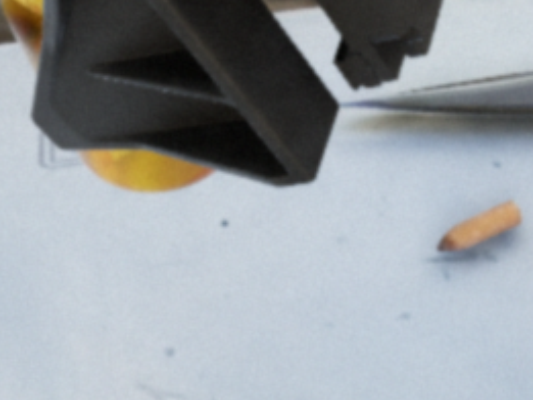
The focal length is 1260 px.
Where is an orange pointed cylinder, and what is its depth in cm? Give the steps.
Location: (485, 221)
Edges: (437, 246), (520, 209)
Size in pixels = √((520 - 437)² + (246 - 209)²) = 91 px
True size ≈ 2.9 cm
Distance from the camera = focal length · true size / size in pixels = 1260 · 2.9 / 91 = 40.2 cm
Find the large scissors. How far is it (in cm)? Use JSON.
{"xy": [499, 94], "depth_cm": 43.0}
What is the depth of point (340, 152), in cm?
42.5
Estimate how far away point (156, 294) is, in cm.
38.9
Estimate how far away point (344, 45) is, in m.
0.244
